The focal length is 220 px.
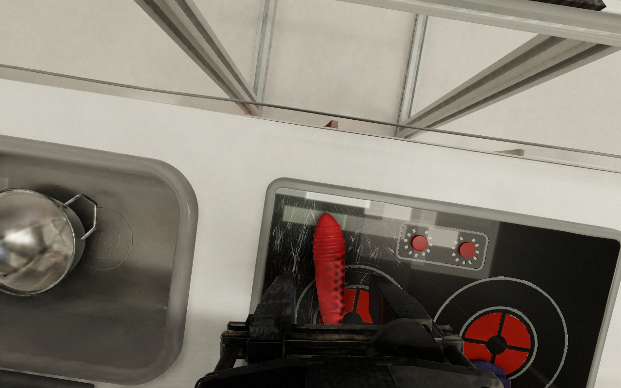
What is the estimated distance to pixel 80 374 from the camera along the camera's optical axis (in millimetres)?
171

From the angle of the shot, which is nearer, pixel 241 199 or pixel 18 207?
pixel 241 199

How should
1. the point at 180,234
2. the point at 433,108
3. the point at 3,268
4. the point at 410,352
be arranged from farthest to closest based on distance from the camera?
the point at 433,108
the point at 3,268
the point at 180,234
the point at 410,352

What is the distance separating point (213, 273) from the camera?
173 mm

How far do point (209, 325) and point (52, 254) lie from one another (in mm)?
195

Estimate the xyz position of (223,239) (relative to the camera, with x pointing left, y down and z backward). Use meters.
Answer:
(0.068, 0.035, -0.171)

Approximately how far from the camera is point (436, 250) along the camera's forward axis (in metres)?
0.17

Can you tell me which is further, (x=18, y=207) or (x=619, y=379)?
(x=18, y=207)

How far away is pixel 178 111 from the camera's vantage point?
165mm

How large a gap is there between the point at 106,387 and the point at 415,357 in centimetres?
24.7

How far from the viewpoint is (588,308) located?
167 mm

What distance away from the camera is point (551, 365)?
0.17 meters

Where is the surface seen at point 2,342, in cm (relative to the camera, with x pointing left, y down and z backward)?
(25.4, 12.2, -18.1)

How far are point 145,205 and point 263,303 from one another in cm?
19.5

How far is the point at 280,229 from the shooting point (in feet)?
0.54

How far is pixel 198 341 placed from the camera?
17.6cm
